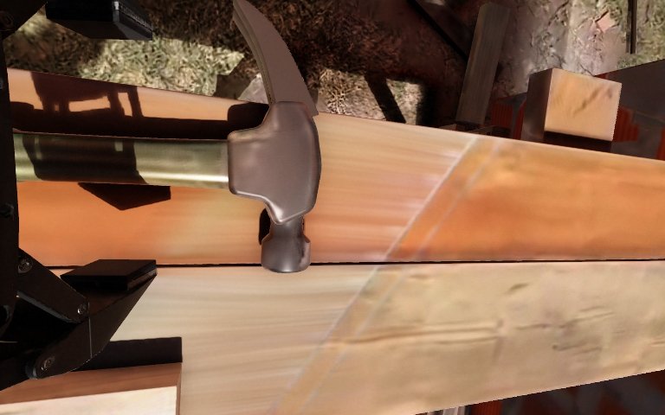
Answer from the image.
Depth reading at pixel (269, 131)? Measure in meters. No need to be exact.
0.16
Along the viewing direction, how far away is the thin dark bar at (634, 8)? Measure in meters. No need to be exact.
1.16
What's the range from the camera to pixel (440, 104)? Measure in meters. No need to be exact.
0.99
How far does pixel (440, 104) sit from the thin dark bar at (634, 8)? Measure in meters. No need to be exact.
0.87
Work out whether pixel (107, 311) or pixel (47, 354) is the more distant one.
pixel (107, 311)
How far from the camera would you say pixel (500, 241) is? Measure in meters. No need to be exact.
0.25
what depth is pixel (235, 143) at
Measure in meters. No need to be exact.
0.16
